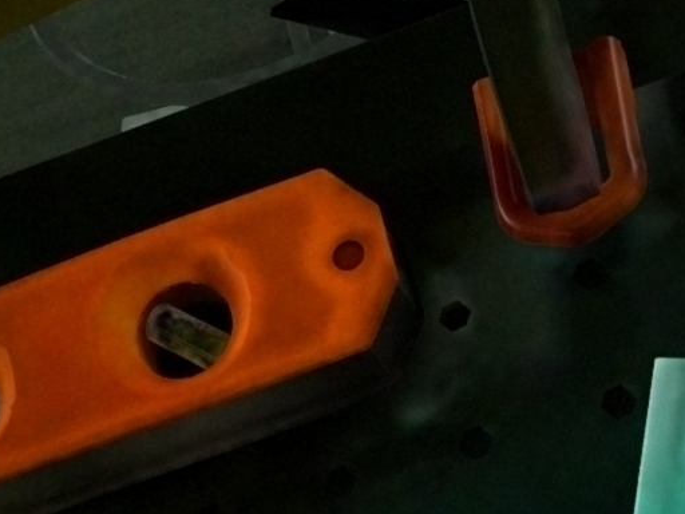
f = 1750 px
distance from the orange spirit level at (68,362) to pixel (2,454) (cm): 2.0
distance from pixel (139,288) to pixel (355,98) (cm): 7.0
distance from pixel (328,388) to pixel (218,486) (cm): 2.7
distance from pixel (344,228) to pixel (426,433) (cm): 3.9
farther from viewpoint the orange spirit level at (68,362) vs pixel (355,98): pixel (355,98)
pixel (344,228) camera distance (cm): 30.9
